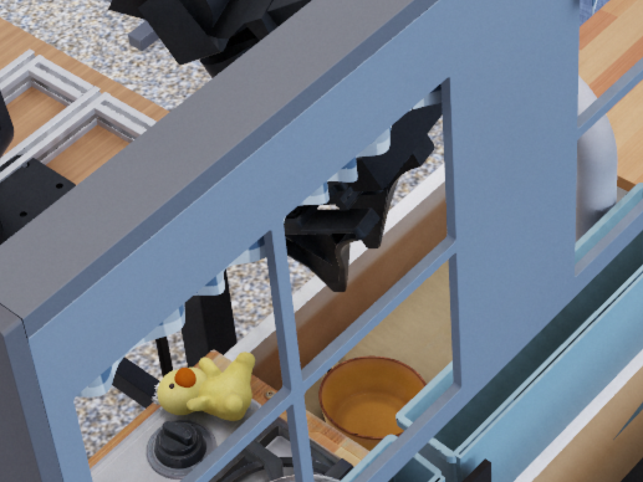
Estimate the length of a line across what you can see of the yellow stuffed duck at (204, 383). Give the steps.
Real size ~ 6.2 cm
Edge pixels: (160, 380), (249, 387)
Size in the image = sqrt((249 - 160)**2 + (387 - 380)**2) = 89 px
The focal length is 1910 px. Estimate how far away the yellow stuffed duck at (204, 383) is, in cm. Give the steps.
Distance from the camera = focal length * real size / size in the image = 1910 * 6.2 / 89 = 133.1 cm
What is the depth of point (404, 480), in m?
1.119
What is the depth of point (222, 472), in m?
1.287
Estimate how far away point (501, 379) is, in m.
1.185
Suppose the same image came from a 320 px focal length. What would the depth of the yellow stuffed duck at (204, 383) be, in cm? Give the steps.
Distance from the camera = focal length * real size / size in the image = 320 * 6.2 / 89 = 22.3 cm
